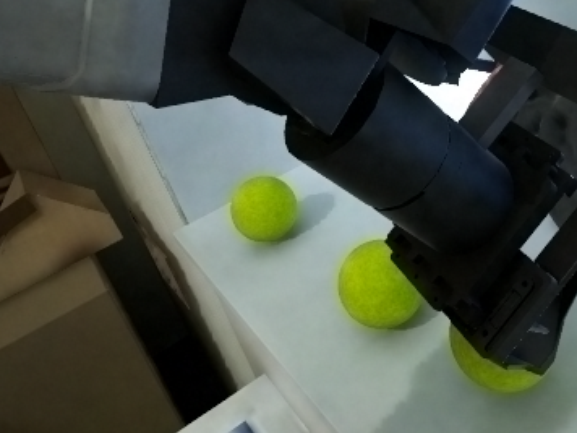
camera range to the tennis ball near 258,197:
0.651 m.
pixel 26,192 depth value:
1.083 m.
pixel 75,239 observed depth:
1.133 m.
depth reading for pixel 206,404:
1.757 m.
